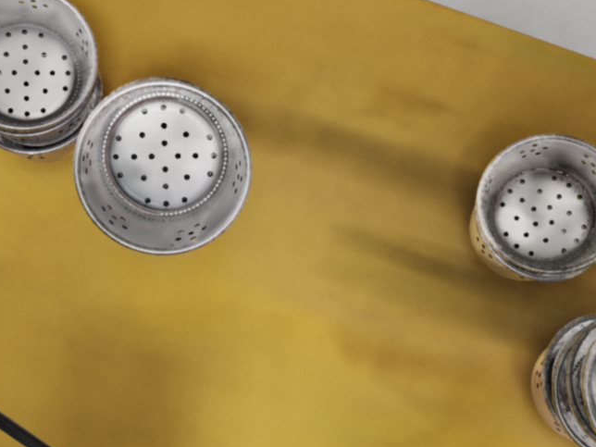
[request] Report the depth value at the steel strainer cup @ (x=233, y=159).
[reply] 14.8 inches
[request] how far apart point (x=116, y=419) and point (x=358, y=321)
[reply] 5.8 inches
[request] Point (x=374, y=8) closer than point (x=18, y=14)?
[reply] No
